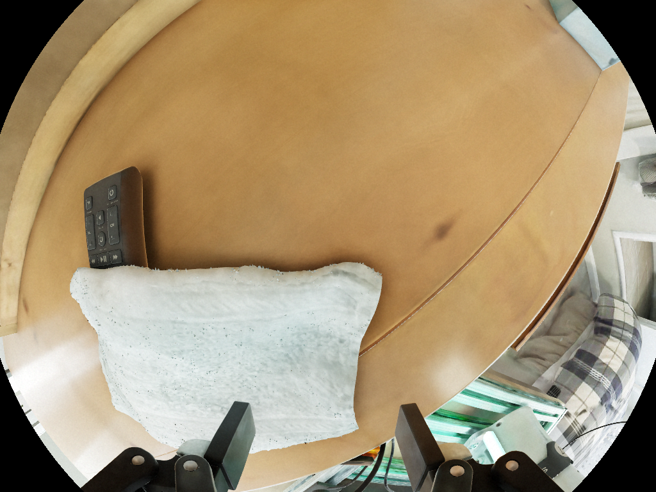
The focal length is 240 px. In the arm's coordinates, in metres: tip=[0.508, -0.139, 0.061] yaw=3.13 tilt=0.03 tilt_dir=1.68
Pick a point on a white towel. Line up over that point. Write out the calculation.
White towel: at (312, 335)
Going straight down, the gripper lands at: (325, 387)
Offset right in the image: about -0.006 m
Offset up in the image: about 0.028 m
Image right, in the arm's axes = (cos(yaw), sin(yaw)) = (cos(3.13), sin(3.13)) = (-1.000, 0.012)
Image up, in the arm's axes = (-sin(yaw), cos(yaw)) = (-0.012, -1.000)
Move = offset right * image right + offset up * image up = -0.006 * (-1.000, 0.012) + 0.028 * (-0.012, -1.000) = (0.006, -0.028) m
Goal = tip + move = (0.508, -0.139) + (0.006, -0.028) = (0.514, -0.167) m
Length of the move = sqrt(0.006^2 + (-0.028)^2) = 0.029 m
Already lined up (within 0.02 m)? 0.029 >= 0.02, so no
